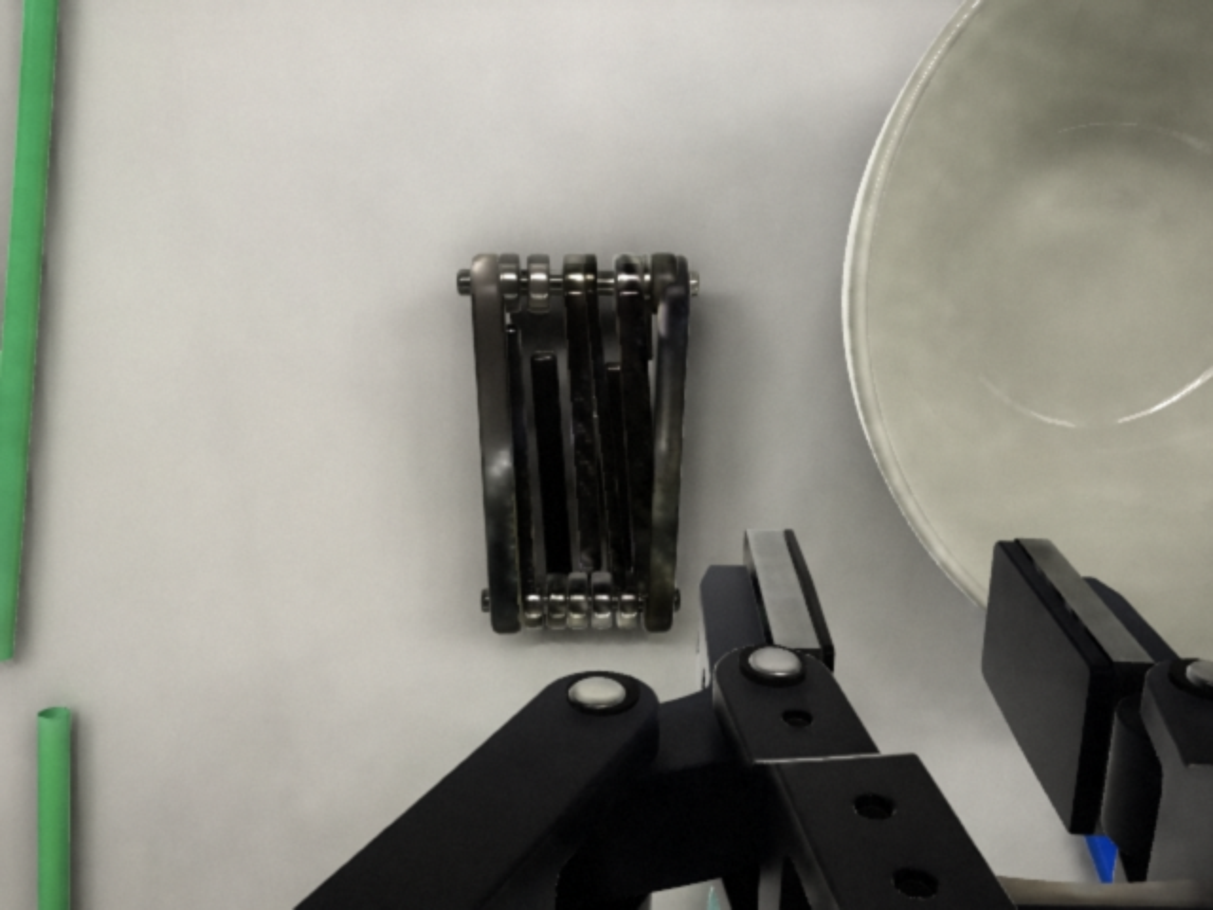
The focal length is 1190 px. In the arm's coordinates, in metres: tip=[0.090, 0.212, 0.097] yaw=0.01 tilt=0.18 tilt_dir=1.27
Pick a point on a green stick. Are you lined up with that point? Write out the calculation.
Green stick: at (50, 857)
Spot straight below the gripper: (739, 456)
Error right in the picture ≈ -0.170 m
Error up in the picture ≈ -0.101 m
Picture right, in the arm's axes = (cos(yaw), sin(yaw)) = (cos(0.01), sin(0.01)) = (1.000, 0.010)
Picture up, in the arm's axes = (-sin(yaw), cos(yaw)) = (-0.010, 1.000)
Move = error right * picture right + error up * picture up = -0.170 * (1.000, 0.010) + (-0.101) * (-0.010, 1.000) = (-0.169, -0.103) m
Goal = tip + move = (0.090, 0.212) + (-0.169, -0.103) = (-0.079, 0.109) m
Distance to move = sqrt((-0.169)^2 + (-0.103)^2) = 0.198 m
Lined up (within 0.02 m)? 0.198 >= 0.02, so no
